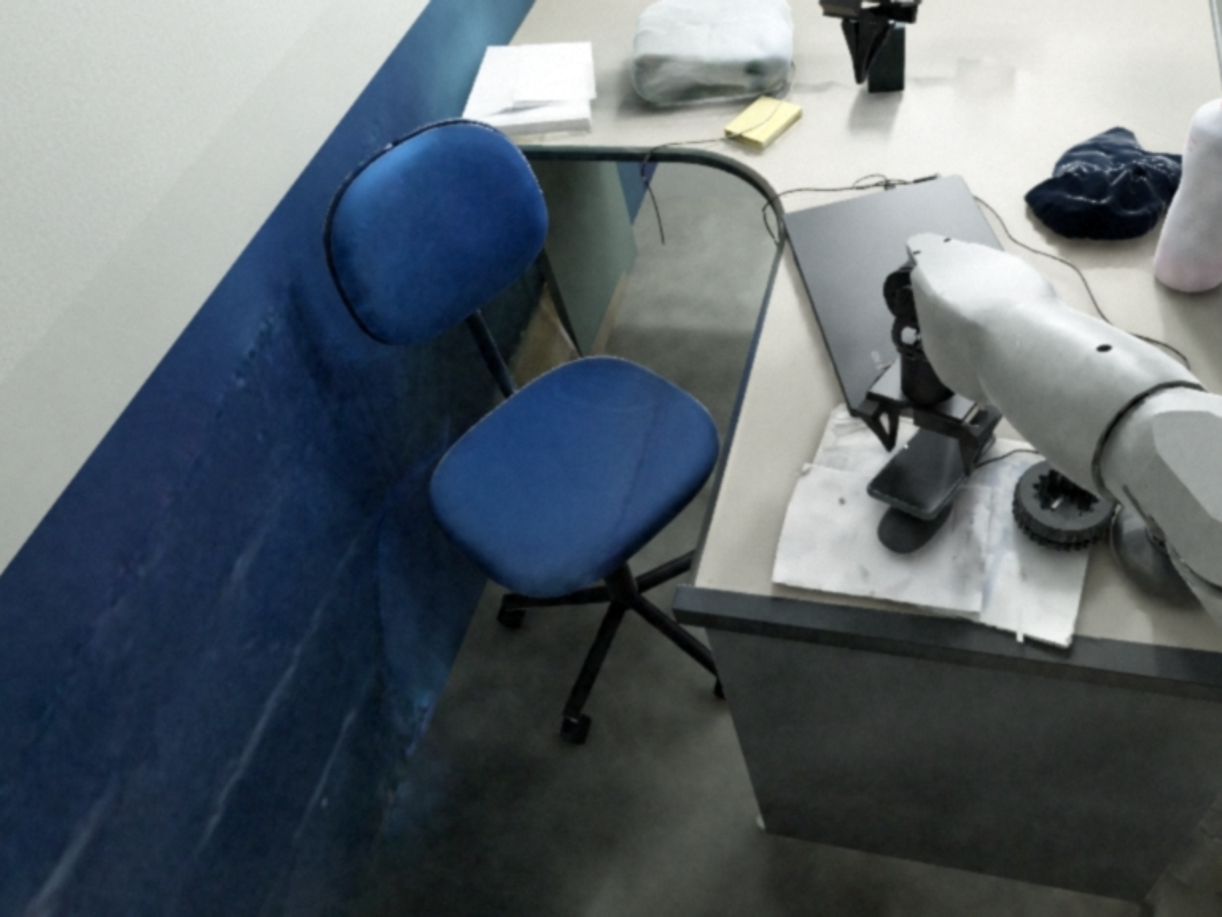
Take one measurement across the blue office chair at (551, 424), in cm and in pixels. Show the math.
Actual size: about 39.5 cm
Opposite edges: (428, 496), (647, 368)
Size in the image = sqrt((647 - 428)^2 + (496 - 368)^2) = 254 px
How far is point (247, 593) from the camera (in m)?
1.302
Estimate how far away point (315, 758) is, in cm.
147.9
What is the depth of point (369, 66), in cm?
145.9
